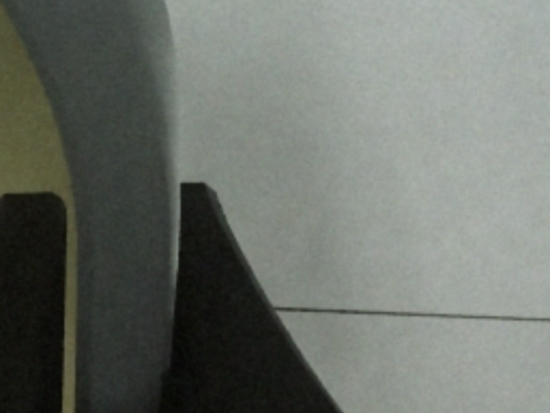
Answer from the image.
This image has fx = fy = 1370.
From the camera's point of view, which is nearer: the spot at pixel (13, 115) or the spot at pixel (183, 343)?
The spot at pixel (183, 343)
From where this photo was taken, how far away is the spot at pixel (377, 276)? I need it in cm.
Around 49.7 cm
What is the distance between the camera and the spot at pixel (299, 76)? I need it in cm.
Around 54.4 cm
Along the viewing direction, how far away is the spot at pixel (56, 207)? I need it in cm.
Around 12.5 cm
